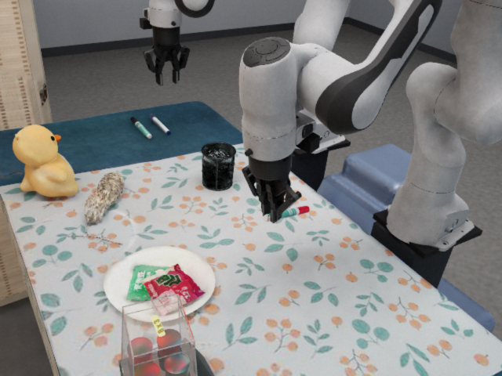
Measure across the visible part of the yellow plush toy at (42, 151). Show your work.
Actual size ≈ 17.4 cm
Edges: (37, 124), (51, 196)
Size in the image = √((51 − 37)² + (196 − 124)²) = 73 px
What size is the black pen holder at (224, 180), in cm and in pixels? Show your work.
Actual size ≈ 13.1 cm
Edges: (218, 141), (218, 190)
Size in the image = 190 − 141 = 49 px
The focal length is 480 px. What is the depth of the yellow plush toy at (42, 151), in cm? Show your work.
Distance = focal length × actual size / size in the image = 480 × 17.4 / 73 = 114.4 cm
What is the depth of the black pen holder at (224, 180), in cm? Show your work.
Distance = focal length × actual size / size in the image = 480 × 13.1 / 49 = 128.3 cm
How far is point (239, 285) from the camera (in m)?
0.97
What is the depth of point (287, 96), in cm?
70.2
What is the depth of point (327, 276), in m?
1.01
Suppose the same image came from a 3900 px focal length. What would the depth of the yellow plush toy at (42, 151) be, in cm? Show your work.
Distance = focal length × actual size / size in the image = 3900 × 17.4 / 73 = 929.6 cm
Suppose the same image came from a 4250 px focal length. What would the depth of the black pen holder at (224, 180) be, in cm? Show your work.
Distance = focal length × actual size / size in the image = 4250 × 13.1 / 49 = 1136.2 cm
